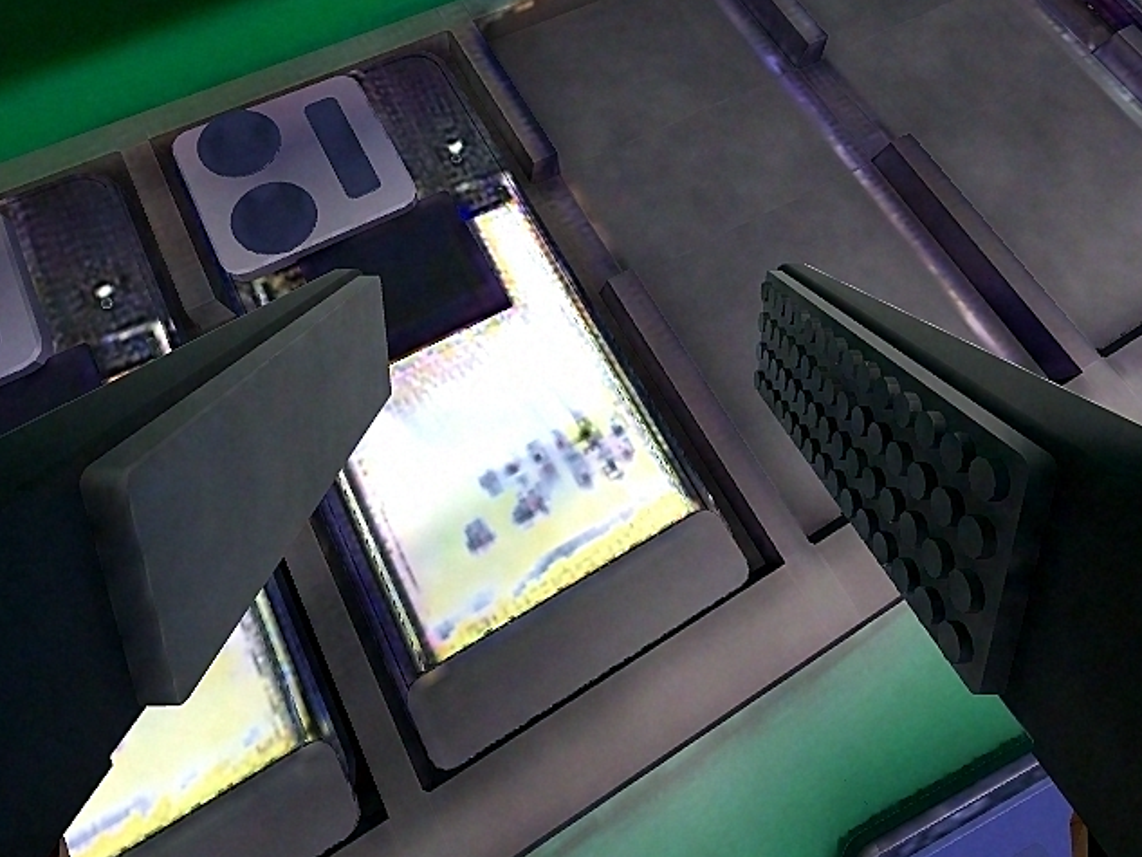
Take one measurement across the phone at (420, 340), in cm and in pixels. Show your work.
Physical size ≈ 16.0 cm
Endpoints: (290, 92), (597, 677)
Size in pixels = sqrt((597 - 290)^2 + (677 - 92)^2) = 661 px
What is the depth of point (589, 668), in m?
0.136
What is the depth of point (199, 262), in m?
0.161
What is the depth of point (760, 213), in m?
0.187
